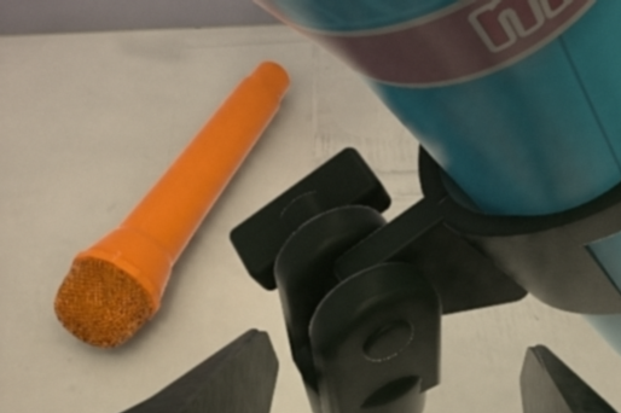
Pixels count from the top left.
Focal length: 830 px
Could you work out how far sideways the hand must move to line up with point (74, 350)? left by 180 mm
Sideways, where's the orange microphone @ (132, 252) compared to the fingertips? left by 144 mm
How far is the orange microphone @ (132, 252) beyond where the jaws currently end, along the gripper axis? about 194 mm
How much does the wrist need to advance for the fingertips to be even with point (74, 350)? about 161 mm
